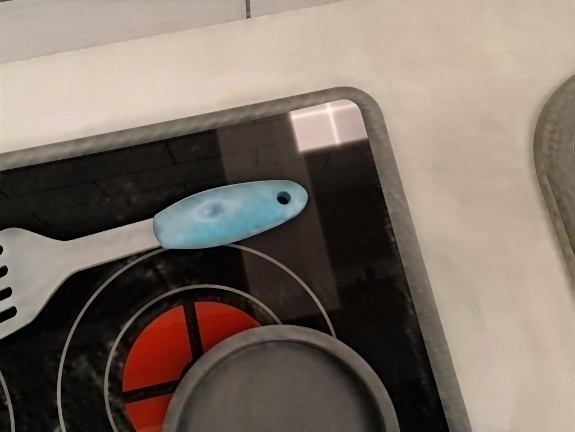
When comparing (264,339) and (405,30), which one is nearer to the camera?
(264,339)

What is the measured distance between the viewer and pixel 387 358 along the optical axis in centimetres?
20.2

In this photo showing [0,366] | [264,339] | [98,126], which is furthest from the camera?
[98,126]

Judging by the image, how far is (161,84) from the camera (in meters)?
0.230

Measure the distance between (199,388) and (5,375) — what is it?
0.069 meters

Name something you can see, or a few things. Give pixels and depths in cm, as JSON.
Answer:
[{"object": "spatula", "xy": [59, 261], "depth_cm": 19.2}]

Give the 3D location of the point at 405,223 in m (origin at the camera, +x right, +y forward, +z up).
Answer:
(0.041, 0.214, -0.002)

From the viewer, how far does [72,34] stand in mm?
222

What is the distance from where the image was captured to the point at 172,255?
8.23 inches

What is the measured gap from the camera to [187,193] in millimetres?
215

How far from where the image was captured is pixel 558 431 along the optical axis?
0.202m

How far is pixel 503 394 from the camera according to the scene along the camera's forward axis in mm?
205

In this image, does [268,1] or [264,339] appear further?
[268,1]

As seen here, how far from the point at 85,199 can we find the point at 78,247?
2.5 centimetres

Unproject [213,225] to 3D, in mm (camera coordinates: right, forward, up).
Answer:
(-24, 200, -3)

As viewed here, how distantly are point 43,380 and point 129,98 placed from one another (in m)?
0.103

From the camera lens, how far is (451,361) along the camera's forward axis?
0.668ft
